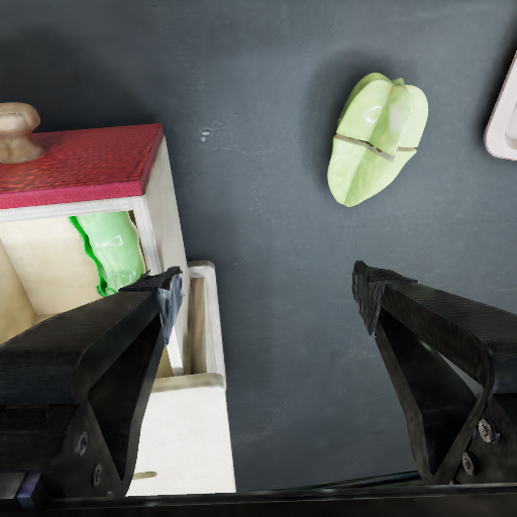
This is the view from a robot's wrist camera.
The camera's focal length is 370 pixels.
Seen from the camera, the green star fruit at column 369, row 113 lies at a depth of 19.1 centimeters.
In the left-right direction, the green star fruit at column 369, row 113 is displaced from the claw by 5.7 centimeters to the right.
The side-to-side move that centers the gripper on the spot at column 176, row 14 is 4.1 centimeters to the left.
